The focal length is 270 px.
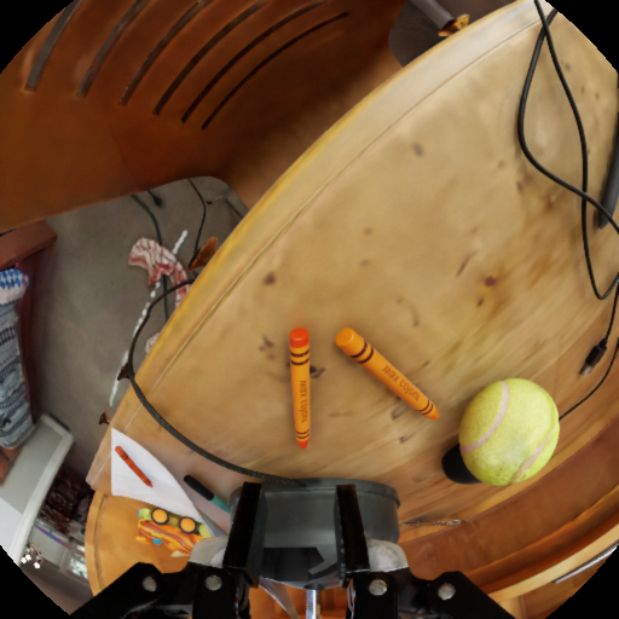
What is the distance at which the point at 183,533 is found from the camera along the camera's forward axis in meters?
0.257

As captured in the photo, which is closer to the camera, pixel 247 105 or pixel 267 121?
pixel 247 105

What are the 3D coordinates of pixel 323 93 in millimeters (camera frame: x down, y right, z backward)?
(-317, 20, -305)

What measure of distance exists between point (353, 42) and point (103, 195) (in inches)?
13.49

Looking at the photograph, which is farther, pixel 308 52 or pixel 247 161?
pixel 247 161

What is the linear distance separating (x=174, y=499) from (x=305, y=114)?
1.814ft

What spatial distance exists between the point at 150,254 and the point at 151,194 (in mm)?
210

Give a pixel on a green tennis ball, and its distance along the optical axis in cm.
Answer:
(512, 408), 9.7 cm

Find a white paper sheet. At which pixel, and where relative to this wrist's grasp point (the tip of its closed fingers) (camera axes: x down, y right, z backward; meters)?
[173, 499], offset (0.158, -0.161, -0.151)

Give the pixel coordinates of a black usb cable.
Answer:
(597, 353)

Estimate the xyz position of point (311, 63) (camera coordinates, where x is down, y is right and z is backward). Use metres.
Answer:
(-0.306, 0.002, -0.234)

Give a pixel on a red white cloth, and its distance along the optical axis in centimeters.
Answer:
[167,265], 83.2 centimeters

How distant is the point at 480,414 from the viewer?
0.110 m

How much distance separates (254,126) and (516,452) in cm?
43.1

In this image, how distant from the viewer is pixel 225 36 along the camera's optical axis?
125mm

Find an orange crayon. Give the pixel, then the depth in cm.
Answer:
(299,336), 10.6 cm

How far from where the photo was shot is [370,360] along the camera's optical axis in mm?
110

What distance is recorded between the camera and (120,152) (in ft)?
0.518

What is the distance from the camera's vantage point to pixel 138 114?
140 mm

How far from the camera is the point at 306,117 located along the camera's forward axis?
1.094 feet

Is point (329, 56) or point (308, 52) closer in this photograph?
point (308, 52)

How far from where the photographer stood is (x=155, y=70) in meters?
0.115

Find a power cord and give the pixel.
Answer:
(283, 479)
